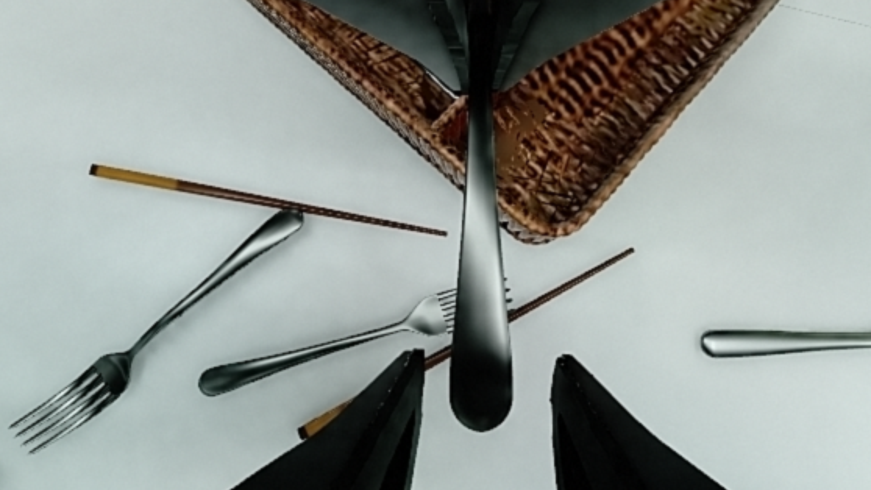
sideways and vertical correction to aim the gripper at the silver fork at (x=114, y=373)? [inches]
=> 8.8 in to the left; 3.7 in down.
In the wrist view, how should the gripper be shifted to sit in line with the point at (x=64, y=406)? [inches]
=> 9.8 in to the left; 4.2 in down.
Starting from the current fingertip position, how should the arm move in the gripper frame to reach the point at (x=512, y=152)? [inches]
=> 0.5 in to the right; 0.9 in up; 6.4 in forward.
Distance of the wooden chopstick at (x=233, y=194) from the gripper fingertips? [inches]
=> Approximately 8.4 in.
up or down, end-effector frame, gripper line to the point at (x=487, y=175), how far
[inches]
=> 1.9 in up.
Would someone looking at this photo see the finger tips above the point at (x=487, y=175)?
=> No.
